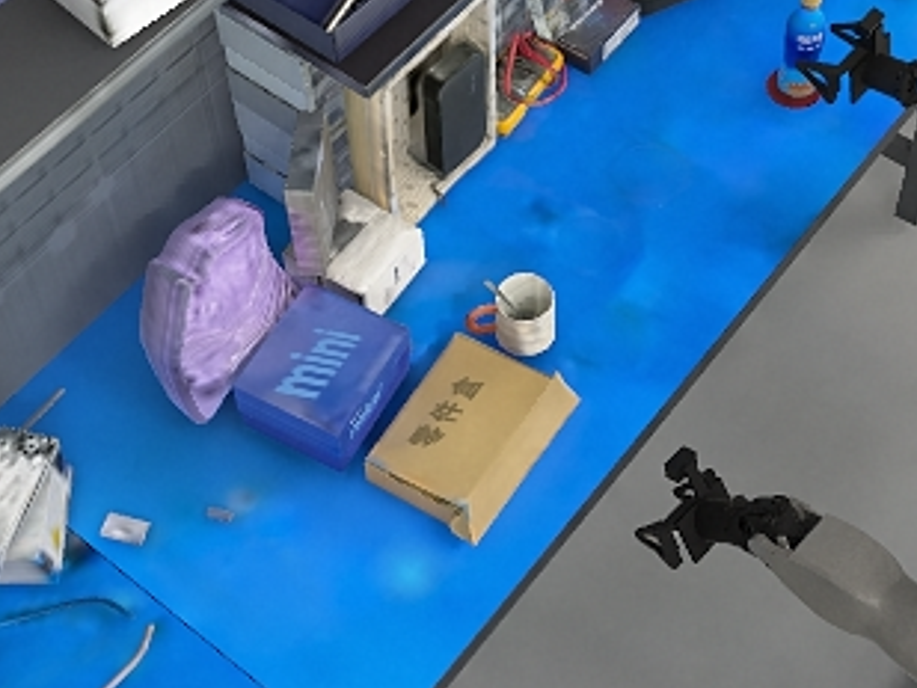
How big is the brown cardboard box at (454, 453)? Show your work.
Real span ~ 24.2 cm
Edge pixels: (416, 507), (521, 362)
Apparent span = sqrt((521 - 416)**2 + (507 - 362)**2) = 179 px
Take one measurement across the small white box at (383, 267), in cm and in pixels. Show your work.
Real span ~ 10.9 cm
Edge pixels: (350, 240), (406, 286)
Apparent span = sqrt((406 - 350)**2 + (286 - 240)**2) = 72 px
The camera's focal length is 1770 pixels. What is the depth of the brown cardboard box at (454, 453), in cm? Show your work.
Distance = focal length * real span / apparent span = 1770 * 24.2 / 179 = 239.3 cm
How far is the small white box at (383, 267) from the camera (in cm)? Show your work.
Distance = focal length * real span / apparent span = 1770 * 10.9 / 72 = 268.0 cm
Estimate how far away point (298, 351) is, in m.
2.375
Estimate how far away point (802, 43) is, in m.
2.650
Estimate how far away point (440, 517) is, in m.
2.301
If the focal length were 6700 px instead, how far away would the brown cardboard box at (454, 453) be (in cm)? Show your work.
Distance = focal length * real span / apparent span = 6700 * 24.2 / 179 = 905.8 cm
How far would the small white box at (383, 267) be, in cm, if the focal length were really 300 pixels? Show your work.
Distance = focal length * real span / apparent span = 300 * 10.9 / 72 = 45.4 cm
